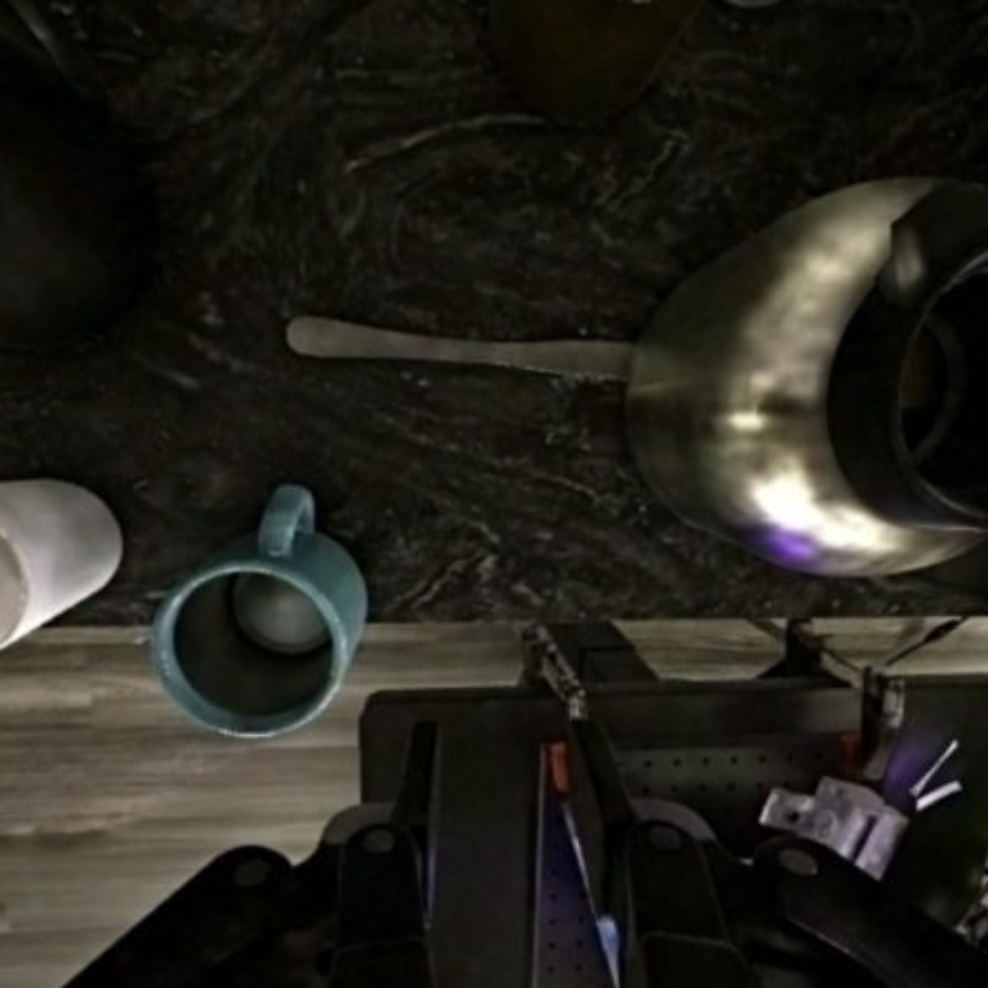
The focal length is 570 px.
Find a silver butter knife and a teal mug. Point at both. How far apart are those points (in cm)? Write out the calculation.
Silver butter knife: pixel (374, 343), depth ≈ 29.9 cm
Teal mug: pixel (292, 599), depth ≈ 32.1 cm
Gap in the image plane ≈ 14.6 cm
Depth gap = 32.1 − 29.9 = 2.2 cm
Straight-line distance = √(gap in the image plane² + depth gap²) = √(14.6² + 2.2²) = 14.8 cm
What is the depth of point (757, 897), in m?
0.085
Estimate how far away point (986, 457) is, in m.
0.220
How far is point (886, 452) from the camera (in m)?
0.183
